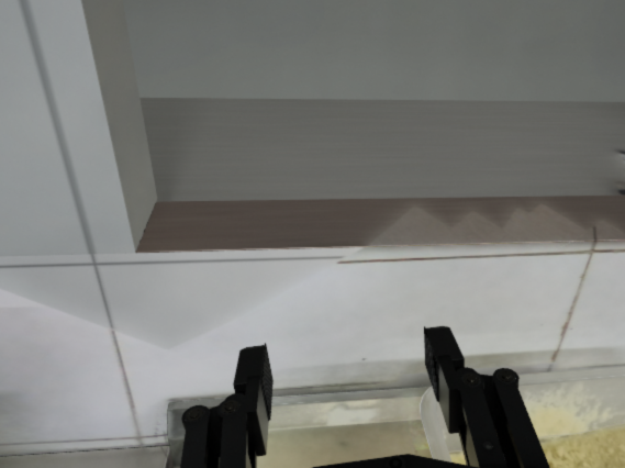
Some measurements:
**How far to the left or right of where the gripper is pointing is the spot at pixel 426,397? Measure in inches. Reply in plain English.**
About 4.1 inches right.

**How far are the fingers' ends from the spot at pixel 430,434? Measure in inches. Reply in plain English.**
roughly 14.9 inches

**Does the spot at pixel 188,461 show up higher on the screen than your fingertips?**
No.

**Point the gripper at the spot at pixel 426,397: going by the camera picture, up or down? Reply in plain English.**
Head down to aim at the spot at pixel 426,397.

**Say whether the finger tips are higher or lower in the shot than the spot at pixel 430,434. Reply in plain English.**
In the shot, the finger tips appear higher than the spot at pixel 430,434.

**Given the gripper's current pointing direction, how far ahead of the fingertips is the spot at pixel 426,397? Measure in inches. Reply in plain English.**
Estimated 10.1 inches.

